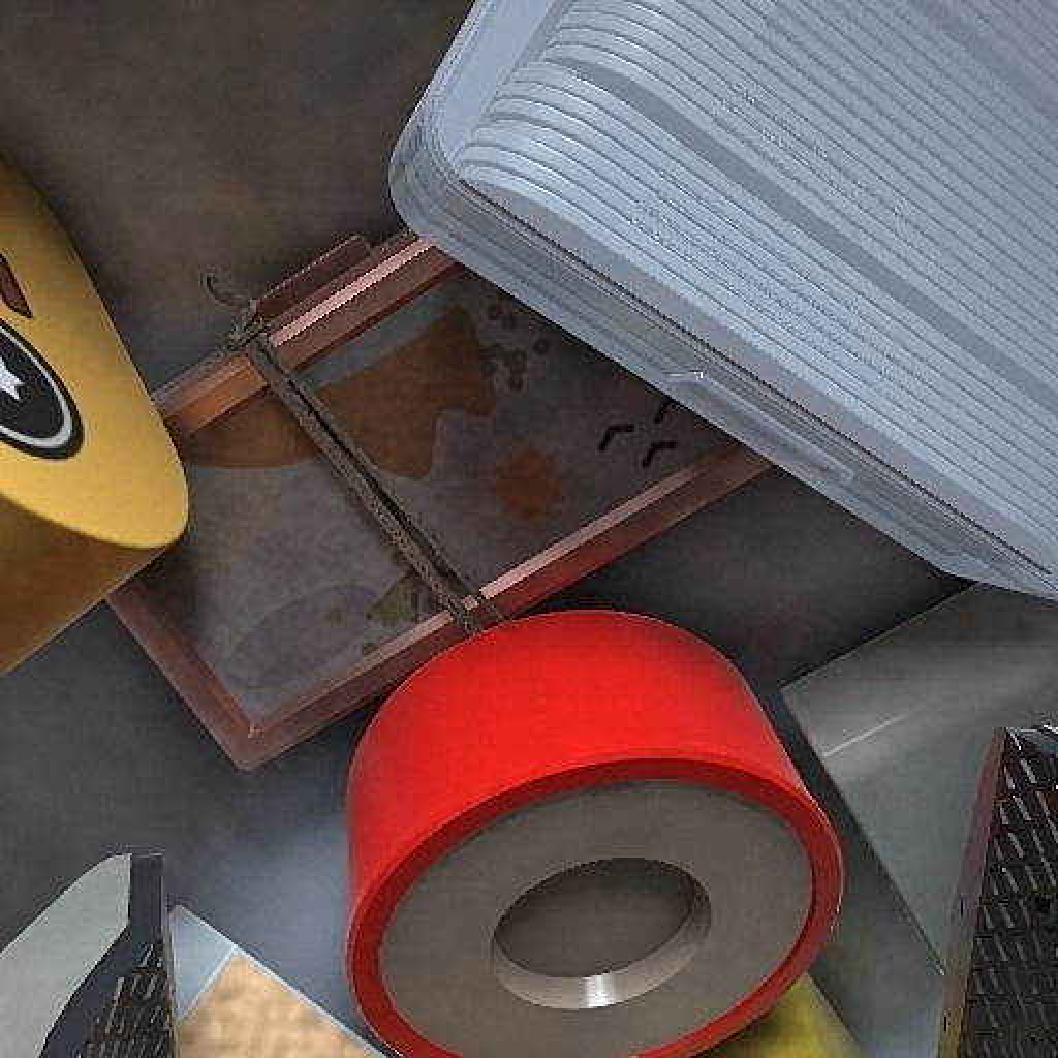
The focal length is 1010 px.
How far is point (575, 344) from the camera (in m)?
0.105
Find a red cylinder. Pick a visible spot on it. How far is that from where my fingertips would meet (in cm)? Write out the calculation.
Where the fingertips would meet: pixel (559, 880), depth ≈ 10.3 cm
Red cylinder: pixel (637, 817), depth ≈ 9.7 cm
Ahead = object depth - fingertip depth = 9.7 - 10.3 = -0.6 cm
Right of the fingertips ≈ 0.7 cm
Down from the fingertips ≈ -0.8 cm
Distance = √(ahead² + right² + down²) = √((-0.6)² + 0.7² + (-0.8)²) = 1.2 cm
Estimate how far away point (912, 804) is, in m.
0.112
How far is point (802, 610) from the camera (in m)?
0.129
